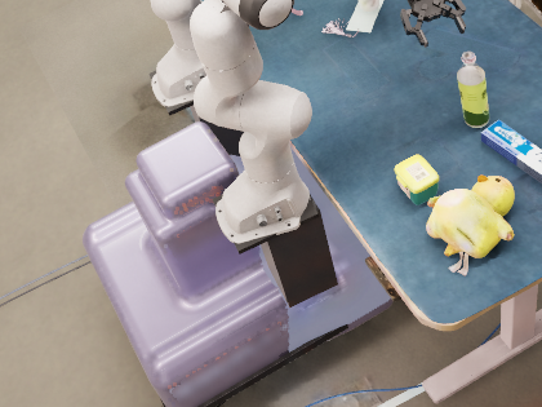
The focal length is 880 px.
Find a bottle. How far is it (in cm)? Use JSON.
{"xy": [472, 83], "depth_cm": 198.0}
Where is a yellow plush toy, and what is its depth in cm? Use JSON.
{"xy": [463, 230], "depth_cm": 183.3}
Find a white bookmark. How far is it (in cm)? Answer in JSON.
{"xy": [356, 21], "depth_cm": 241.1}
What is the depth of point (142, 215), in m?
2.225
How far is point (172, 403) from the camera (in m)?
2.344
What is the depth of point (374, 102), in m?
2.214
